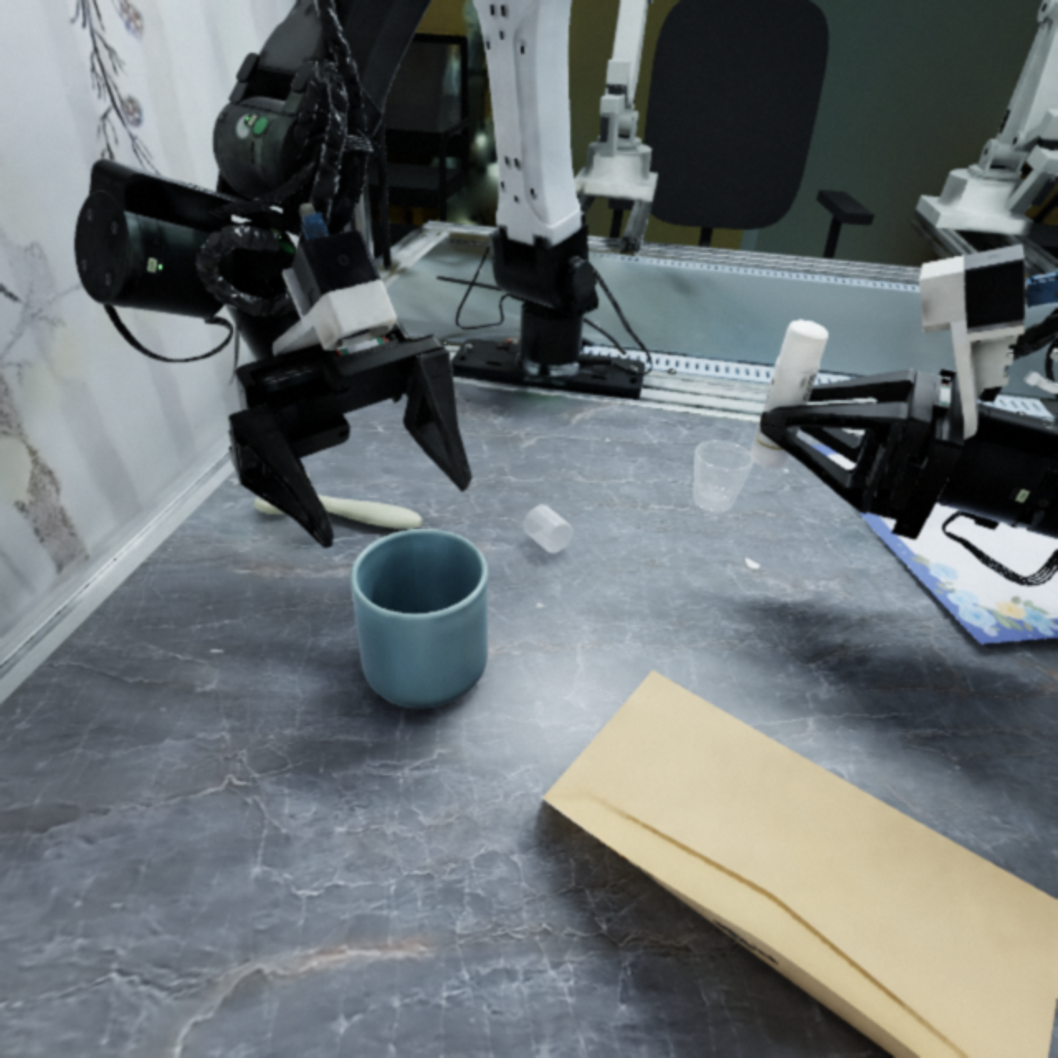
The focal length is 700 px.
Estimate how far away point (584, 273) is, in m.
0.64
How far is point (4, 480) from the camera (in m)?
0.48
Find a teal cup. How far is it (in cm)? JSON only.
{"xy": [417, 627], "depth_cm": 35.2}
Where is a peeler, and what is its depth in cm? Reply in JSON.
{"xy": [402, 516], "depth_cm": 52.0}
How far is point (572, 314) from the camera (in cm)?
67.0
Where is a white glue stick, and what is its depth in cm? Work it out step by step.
Position in the image: (787, 389)
Edges: (783, 406), (811, 322)
Size in pixels = √((811 - 783)² + (406 - 322)²) = 89 px
Physical size ≈ 5.1 cm
Depth = focal length × physical size / size in pixels = 700 × 5.1 / 89 = 40.1 cm
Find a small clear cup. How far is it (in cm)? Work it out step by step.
Position in the image: (719, 485)
Edges: (724, 441), (724, 510)
Size in pixels = 510 - 441 = 69 px
Physical size ≈ 5.6 cm
Depth = focal length × physical size / size in pixels = 700 × 5.6 / 69 = 56.8 cm
